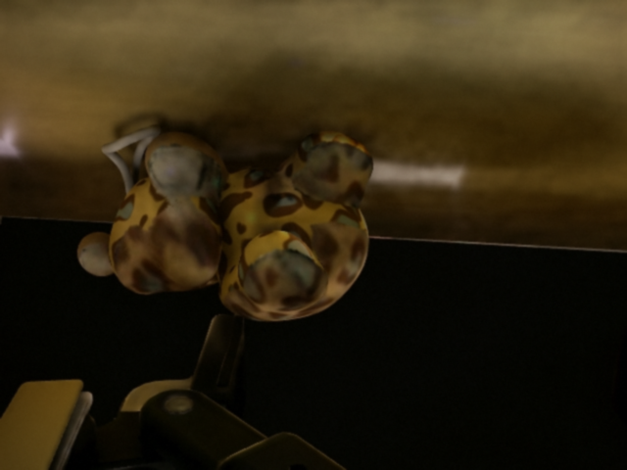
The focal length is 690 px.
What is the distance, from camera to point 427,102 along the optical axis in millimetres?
144

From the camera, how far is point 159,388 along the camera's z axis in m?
0.126

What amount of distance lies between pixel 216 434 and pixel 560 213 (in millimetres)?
138

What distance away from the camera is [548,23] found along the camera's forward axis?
4.63 inches

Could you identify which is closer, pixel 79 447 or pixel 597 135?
pixel 79 447

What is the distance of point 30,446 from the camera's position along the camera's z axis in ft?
0.304

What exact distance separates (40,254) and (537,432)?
0.537 feet

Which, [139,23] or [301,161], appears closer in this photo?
[139,23]

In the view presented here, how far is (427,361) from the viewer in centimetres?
21.5

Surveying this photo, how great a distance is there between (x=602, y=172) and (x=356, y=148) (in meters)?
0.068

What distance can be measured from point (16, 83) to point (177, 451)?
85 millimetres

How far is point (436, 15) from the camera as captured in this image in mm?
116

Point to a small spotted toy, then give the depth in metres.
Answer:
(249, 228), 0.147 metres

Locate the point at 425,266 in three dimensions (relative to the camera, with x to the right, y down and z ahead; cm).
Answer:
(3.7, 1.0, 22.5)

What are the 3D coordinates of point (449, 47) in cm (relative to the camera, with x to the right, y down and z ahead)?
(2.5, -3.4, 12.5)

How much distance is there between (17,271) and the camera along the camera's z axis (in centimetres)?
21.2

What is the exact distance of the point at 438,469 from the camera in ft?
0.673

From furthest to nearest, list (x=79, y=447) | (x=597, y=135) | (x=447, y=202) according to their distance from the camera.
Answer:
(x=447, y=202), (x=597, y=135), (x=79, y=447)
